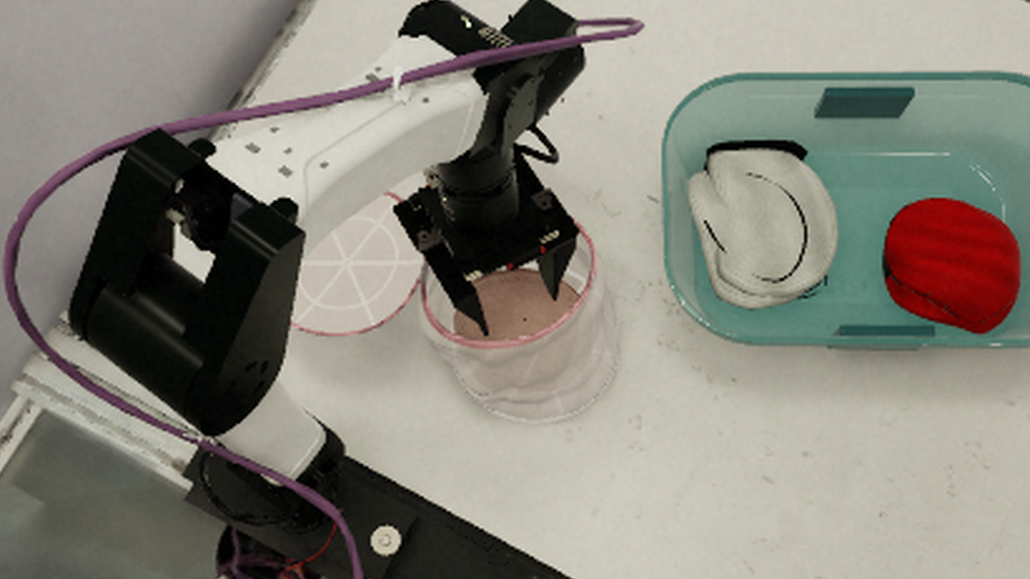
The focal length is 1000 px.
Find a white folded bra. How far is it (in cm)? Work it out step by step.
Pixel: (780, 221)
Endpoints: (743, 140), (788, 302)
Size in pixels = sqrt((788 - 743)^2 + (302 - 140)^2) = 168 px
Actual size ≈ 15.9 cm
Distance from the camera = focal length * actual size / size in pixels = 1000 * 15.9 / 168 = 94.6 cm
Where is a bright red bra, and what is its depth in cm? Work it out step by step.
Pixel: (933, 246)
Endpoints: (884, 242), (1019, 282)
Size in pixels = sqrt((1019 - 884)^2 + (282 - 242)^2) = 141 px
Actual size ≈ 11.7 cm
Distance from the camera = focal length * actual size / size in pixels = 1000 * 11.7 / 141 = 83.0 cm
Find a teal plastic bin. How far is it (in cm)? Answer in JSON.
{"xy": [1023, 121], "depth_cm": 88.2}
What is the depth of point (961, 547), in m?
0.851
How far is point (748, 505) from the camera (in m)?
0.869
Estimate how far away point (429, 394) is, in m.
0.907
